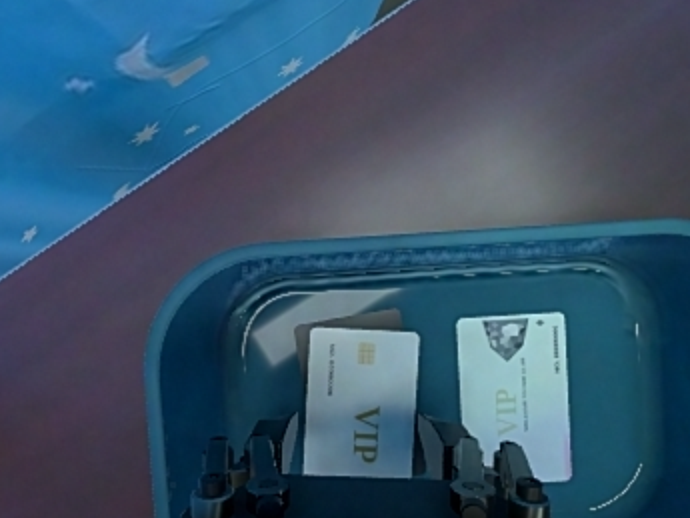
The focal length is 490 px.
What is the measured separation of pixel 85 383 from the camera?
0.25m

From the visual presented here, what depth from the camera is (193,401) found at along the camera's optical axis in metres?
0.20

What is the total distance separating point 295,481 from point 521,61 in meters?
0.23

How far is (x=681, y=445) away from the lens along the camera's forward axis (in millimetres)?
223

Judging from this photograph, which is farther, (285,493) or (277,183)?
(277,183)

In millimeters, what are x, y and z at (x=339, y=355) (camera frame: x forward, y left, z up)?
(239, 4, -49)

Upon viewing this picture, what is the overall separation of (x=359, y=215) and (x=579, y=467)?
171 millimetres

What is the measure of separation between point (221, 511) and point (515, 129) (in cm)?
22.2

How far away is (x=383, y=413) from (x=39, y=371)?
0.589ft

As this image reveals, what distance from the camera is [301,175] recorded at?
0.25 meters

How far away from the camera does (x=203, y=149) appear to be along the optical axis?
0.831ft

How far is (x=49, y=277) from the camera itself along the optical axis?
0.827ft

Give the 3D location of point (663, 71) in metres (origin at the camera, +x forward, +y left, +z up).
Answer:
(0.254, -0.161, 0.094)

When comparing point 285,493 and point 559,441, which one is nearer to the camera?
point 285,493

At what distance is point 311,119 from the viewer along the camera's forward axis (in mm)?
254

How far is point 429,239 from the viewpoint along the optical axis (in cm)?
17.7

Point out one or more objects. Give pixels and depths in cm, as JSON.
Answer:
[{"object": "dark card", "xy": [303, 335], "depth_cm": 24.2}, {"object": "white card", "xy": [371, 379], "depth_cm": 23.9}]

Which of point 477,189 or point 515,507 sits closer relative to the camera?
point 515,507
